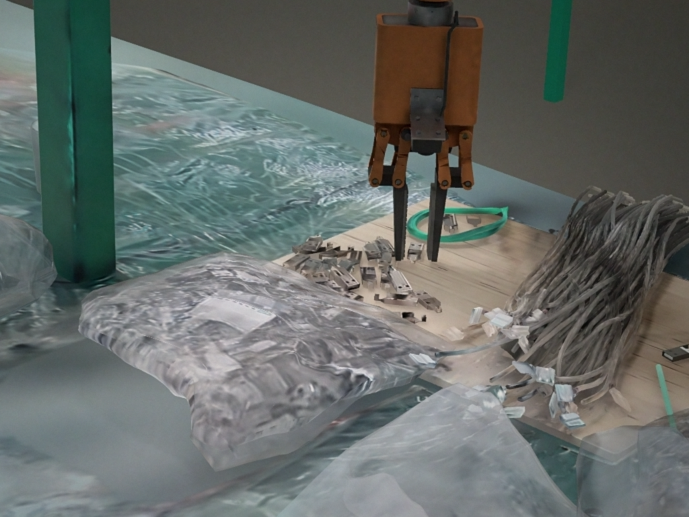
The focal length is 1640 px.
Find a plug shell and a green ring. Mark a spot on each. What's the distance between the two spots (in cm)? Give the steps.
Plug shell: pixel (390, 296), depth ≈ 132.8 cm
Green ring: pixel (499, 224), depth ≈ 145.7 cm
Offset in the image plane ≈ 11.7 cm
Depth offset = 145.7 - 132.8 = 12.9 cm
Total distance = √(offset in the image plane² + depth offset²) = √(11.7² + 12.9²) = 17.4 cm
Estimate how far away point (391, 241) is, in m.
1.442
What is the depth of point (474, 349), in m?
1.197
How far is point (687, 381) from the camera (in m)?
1.215
